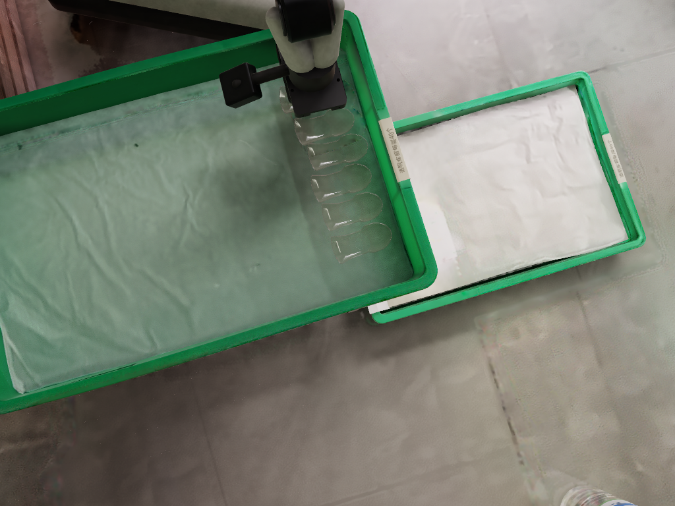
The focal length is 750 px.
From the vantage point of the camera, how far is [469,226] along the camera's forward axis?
146.3 centimetres

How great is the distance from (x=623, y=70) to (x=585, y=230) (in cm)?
37.9

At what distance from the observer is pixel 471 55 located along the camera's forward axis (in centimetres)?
157.7

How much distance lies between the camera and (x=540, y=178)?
1487mm

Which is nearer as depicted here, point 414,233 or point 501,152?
point 414,233

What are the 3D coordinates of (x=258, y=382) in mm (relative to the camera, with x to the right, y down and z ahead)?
(-153, 252, 1466)

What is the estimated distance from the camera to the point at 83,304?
3.168 feet

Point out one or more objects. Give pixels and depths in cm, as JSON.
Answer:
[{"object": "green tray", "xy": [374, 117], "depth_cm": 96.3}]

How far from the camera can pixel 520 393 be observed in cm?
148.8

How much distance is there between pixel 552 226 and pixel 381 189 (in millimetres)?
590

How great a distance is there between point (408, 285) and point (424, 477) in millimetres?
678

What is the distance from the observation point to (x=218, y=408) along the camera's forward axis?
1.456 metres

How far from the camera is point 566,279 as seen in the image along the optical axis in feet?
4.996

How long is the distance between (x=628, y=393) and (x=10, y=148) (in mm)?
1202

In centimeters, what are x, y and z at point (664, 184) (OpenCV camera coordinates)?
(67.5, -14.2, 156.0)

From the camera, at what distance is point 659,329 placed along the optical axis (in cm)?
151.8

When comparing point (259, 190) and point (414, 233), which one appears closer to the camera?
point (414, 233)

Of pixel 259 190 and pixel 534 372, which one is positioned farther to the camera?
pixel 534 372
